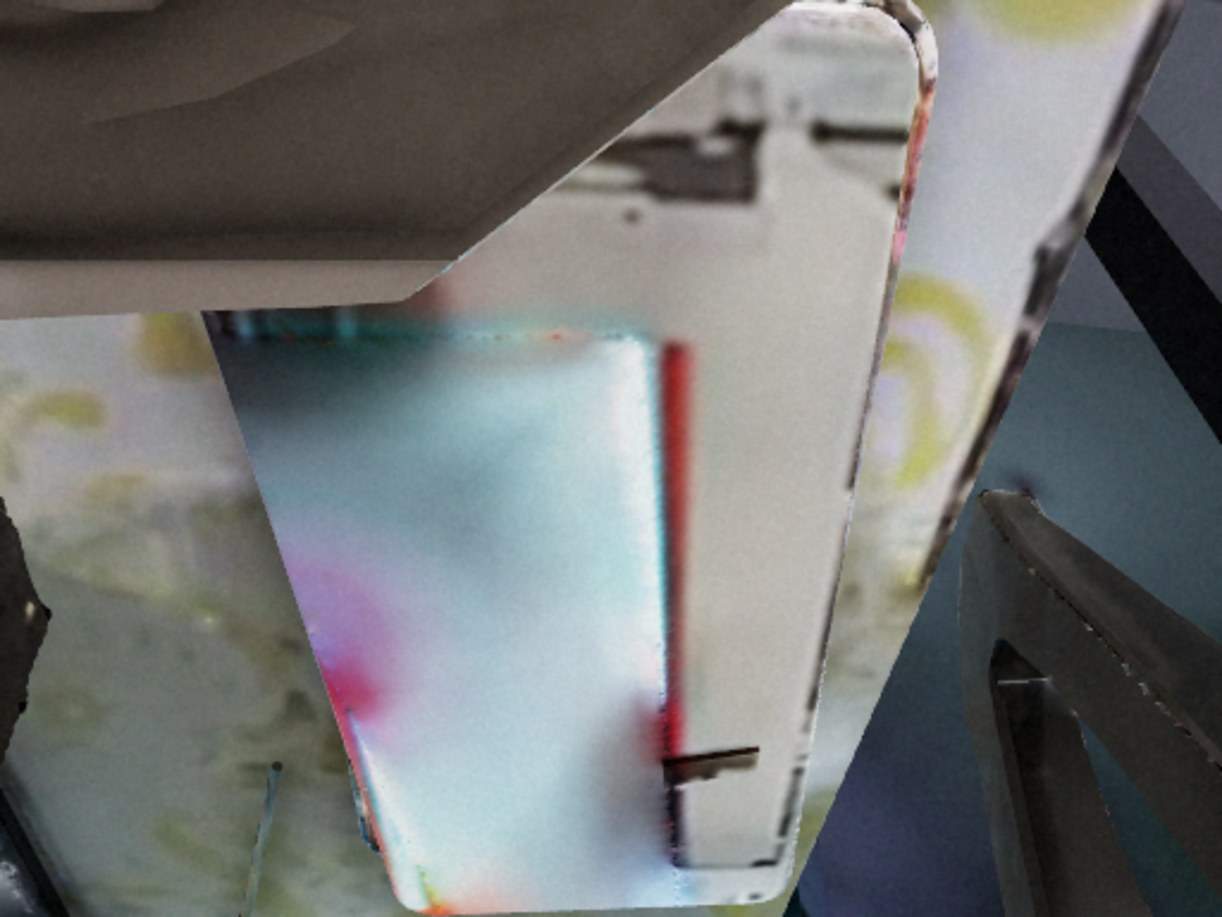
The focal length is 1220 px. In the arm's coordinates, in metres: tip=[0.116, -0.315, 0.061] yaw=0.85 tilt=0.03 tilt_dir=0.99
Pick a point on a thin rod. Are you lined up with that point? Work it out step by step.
Thin rod: at (268, 798)
Spot straight below the gripper: (507, 357)
Gap right in the image ~ -0.049 m
Gap up in the image ~ -0.104 m
Image right, in the arm's axes = (cos(yaw), sin(yaw)) = (cos(0.85), sin(0.85)) = (0.660, 0.751)
Image up, in the arm's axes = (-sin(yaw), cos(yaw)) = (-0.751, 0.660)
Move = gap right * image right + gap up * image up = -0.049 * (0.660, 0.751) + (-0.104) * (-0.751, 0.660) = (0.046, -0.105) m
Goal = tip + move = (0.116, -0.315) + (0.046, -0.105) = (0.162, -0.420) m
Length of the move = sqrt(0.046**2 + (-0.105)**2) = 0.115 m
Lined up (within 0.02 m)? 0.115 >= 0.02, so no
